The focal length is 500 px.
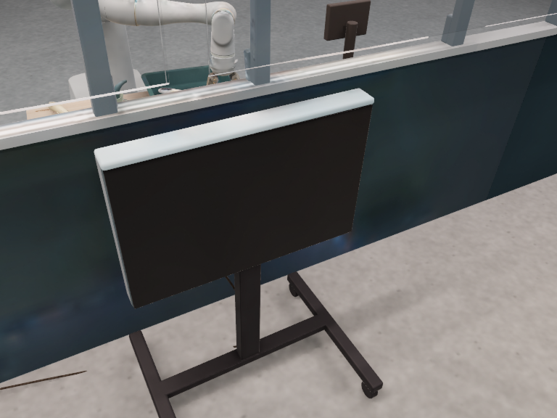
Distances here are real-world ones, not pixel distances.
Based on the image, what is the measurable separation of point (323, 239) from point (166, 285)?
0.421 meters

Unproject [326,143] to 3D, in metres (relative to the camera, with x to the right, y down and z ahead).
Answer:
(0.105, -0.146, 1.100)

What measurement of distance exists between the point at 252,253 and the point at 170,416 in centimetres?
51.6

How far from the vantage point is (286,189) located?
1.123 meters

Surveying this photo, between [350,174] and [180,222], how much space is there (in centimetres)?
43.2

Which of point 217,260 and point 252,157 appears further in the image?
point 217,260

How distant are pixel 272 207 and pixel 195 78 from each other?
112.3cm

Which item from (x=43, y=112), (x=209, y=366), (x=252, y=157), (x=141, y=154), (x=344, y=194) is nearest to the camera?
(x=141, y=154)

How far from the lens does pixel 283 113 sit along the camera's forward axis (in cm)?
102.5

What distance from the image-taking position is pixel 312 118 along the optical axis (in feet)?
3.411

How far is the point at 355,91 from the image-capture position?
111.3cm

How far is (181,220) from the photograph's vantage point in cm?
102.6

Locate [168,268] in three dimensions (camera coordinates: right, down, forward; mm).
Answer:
(-240, 129, 1084)

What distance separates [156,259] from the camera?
3.452 ft

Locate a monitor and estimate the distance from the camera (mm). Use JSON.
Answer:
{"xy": [256, 183], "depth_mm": 1068}

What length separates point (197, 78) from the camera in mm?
2064

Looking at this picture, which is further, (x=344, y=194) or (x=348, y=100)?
(x=344, y=194)

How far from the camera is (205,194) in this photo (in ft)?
3.336
